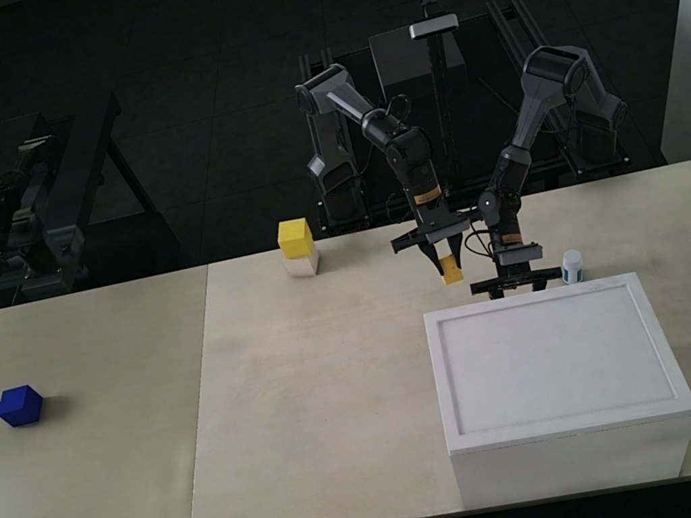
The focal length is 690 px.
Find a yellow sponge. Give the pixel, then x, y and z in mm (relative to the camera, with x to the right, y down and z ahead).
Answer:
[454, 274], at (194, 27, 1223)

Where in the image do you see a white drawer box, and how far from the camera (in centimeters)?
(534, 359), 105.4 centimeters

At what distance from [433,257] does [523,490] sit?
1.340 feet

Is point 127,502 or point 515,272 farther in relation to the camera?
point 127,502

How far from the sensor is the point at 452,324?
1129mm

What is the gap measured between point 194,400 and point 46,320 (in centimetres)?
51.6

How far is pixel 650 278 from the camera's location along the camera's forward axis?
136.6 centimetres

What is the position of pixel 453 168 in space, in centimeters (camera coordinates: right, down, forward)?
(25.2, -21.3, 161.4)

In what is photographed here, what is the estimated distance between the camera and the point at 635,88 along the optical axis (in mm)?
2832

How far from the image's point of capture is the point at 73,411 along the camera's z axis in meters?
1.494

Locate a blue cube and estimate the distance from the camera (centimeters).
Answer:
(16,413), 146.4 centimeters

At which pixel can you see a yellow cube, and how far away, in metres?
(288,238), 1.507 metres

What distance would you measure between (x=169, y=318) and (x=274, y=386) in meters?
0.347

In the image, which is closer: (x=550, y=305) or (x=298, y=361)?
(x=550, y=305)

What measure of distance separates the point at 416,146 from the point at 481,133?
2.298 ft

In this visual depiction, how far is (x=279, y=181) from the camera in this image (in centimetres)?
298.9

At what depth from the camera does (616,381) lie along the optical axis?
100.0 cm

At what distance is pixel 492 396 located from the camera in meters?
1.030

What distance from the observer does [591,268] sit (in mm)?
1416

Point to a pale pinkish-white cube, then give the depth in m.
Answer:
(310, 265), 1.554 m

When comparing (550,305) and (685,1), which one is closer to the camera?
(550,305)

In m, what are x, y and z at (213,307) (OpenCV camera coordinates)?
(-0.305, 0.112, 1.592)
